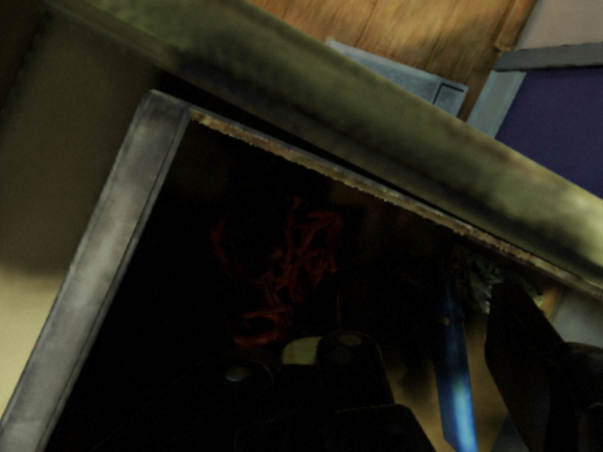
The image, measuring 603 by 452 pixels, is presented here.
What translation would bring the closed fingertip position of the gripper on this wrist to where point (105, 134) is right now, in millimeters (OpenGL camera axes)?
(-82, 46, -12)

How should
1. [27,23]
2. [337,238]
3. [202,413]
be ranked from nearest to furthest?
1. [202,413]
2. [27,23]
3. [337,238]

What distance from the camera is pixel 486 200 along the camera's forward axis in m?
0.132

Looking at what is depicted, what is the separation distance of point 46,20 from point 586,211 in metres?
0.135

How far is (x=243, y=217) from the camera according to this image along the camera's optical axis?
0.166 metres

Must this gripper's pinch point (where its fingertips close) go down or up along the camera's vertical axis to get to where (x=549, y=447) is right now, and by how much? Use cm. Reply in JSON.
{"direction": "down", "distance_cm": 1.9}

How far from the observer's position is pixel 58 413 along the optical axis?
3.97 inches

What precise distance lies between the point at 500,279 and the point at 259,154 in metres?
0.083

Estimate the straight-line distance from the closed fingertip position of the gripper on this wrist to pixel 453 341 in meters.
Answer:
0.028

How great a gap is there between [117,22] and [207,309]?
86 mm

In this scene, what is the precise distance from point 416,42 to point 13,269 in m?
1.143

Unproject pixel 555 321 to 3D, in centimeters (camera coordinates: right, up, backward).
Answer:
(7.9, -3.0, -20.9)

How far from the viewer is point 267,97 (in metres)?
0.122

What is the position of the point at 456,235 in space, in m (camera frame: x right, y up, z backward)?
(0.047, -0.003, -0.202)

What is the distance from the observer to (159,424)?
0.101 m

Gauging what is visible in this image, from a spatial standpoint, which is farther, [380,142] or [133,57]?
[133,57]

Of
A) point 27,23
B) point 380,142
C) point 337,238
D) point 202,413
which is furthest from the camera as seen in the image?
point 337,238

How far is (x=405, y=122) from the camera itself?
4.87 inches

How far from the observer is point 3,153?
0.568 ft

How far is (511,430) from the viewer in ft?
0.683

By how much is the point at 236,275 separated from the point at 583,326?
105 mm

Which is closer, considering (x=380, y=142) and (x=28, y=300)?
(x=380, y=142)

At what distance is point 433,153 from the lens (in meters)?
0.126

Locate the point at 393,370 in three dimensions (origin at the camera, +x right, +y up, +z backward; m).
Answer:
(0.028, -0.044, -0.203)

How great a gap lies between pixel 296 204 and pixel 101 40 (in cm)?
6.6

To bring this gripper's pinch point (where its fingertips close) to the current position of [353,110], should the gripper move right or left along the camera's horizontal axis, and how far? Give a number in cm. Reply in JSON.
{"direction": "left", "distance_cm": 2.2}

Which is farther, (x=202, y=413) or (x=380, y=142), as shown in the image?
(x=380, y=142)
